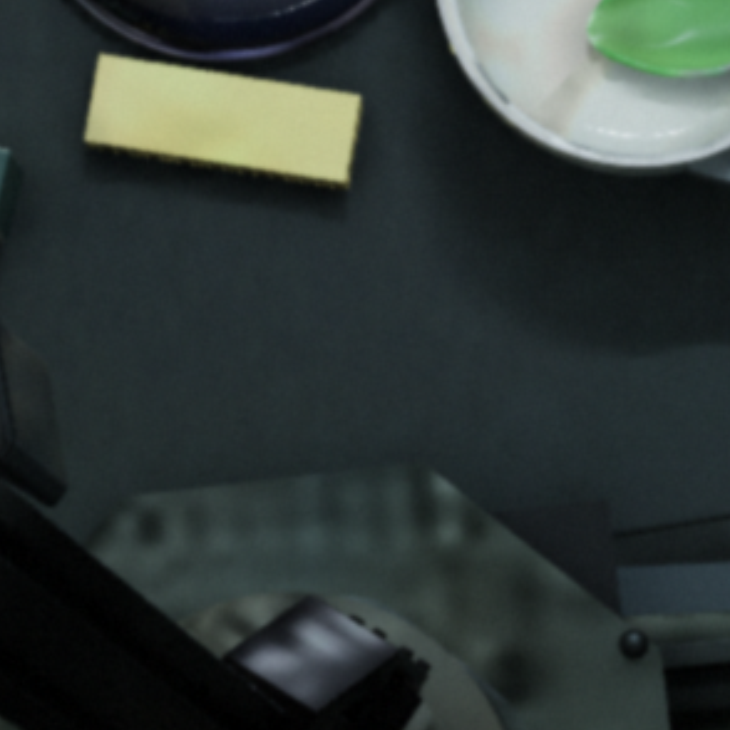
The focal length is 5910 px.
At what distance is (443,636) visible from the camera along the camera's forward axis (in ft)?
5.372

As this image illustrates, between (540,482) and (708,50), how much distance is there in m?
0.133

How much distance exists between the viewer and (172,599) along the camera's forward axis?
164.3cm

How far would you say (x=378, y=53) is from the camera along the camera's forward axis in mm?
1701

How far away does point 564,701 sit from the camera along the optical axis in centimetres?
163.3

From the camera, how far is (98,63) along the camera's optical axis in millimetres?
1692

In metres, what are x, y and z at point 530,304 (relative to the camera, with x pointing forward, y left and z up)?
(1.689, -0.047, 0.017)

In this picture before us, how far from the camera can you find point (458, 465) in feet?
5.524

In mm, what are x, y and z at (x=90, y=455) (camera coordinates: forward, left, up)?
(1690, 78, -26)

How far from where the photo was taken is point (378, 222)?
1.694 m

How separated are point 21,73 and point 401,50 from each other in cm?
11.0

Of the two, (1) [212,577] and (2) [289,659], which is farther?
(1) [212,577]

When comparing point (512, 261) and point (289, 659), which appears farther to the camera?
point (512, 261)

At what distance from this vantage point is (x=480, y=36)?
1.692 metres

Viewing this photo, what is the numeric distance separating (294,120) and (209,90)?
0.026 m

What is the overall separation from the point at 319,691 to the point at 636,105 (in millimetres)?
292
